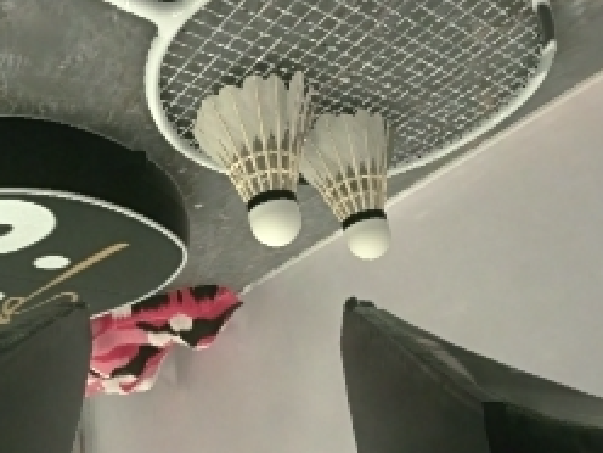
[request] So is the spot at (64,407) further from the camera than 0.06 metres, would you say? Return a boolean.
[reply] True
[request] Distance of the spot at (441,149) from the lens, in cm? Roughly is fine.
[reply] 43 centimetres.
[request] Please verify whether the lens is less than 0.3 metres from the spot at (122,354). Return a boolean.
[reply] False
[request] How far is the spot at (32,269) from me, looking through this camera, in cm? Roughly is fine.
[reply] 37 centimetres.
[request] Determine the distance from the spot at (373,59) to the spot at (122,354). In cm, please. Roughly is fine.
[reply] 47 centimetres.
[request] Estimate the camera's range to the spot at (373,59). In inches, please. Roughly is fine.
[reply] 13 inches.
